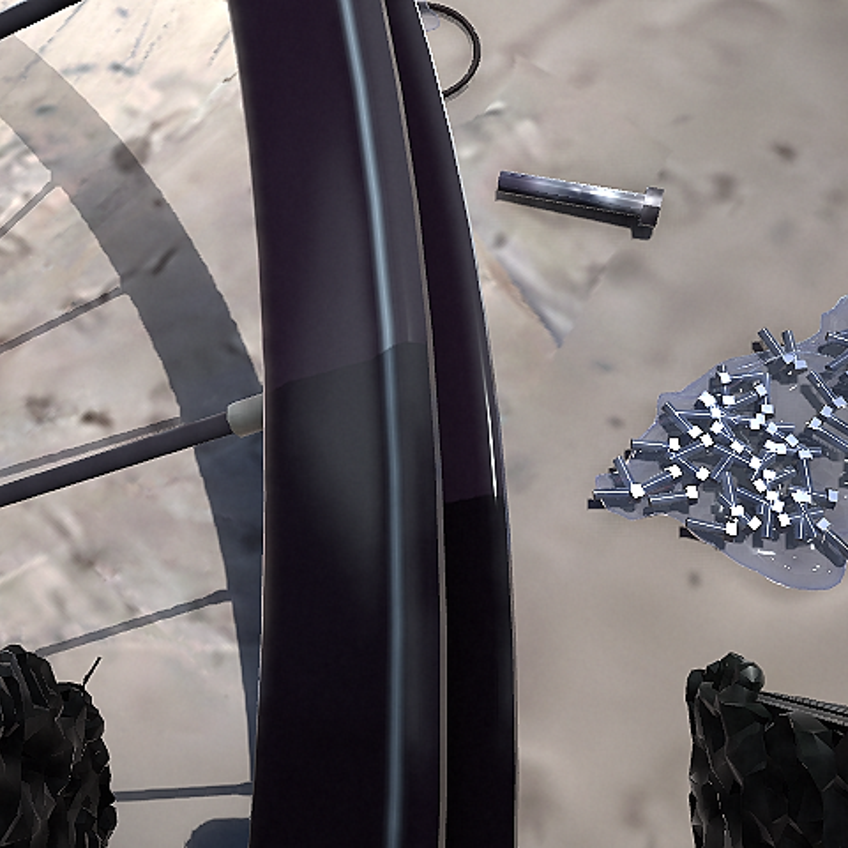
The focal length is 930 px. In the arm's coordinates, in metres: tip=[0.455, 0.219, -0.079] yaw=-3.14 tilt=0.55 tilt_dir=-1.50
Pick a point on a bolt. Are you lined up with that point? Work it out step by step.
Bolt: at (647, 202)
Where the gripper would land: (393, 767)
Error right in the picture ≈ 0.061 m
Error up in the picture ≈ 0.145 m
Picture right, in the arm's axes = (cos(yaw), sin(yaw)) = (cos(-3.14), sin(-3.14)) = (-1.000, -0.002)
Picture up, in the arm's axes = (-sin(yaw), cos(yaw)) = (0.002, -1.000)
Move = error right × picture right + error up × picture up = 0.061 × (-1.000, -0.002) + 0.145 × (0.002, -1.000) = (-0.061, -0.145) m
Goal = tip + move = (0.455, 0.219) + (-0.061, -0.145) = (0.394, 0.074) m
Distance to move = √((-0.061)² + (-0.145)²) = 0.157 m
Lined up (within 0.02 m)? 0.157 ≥ 0.02, so no
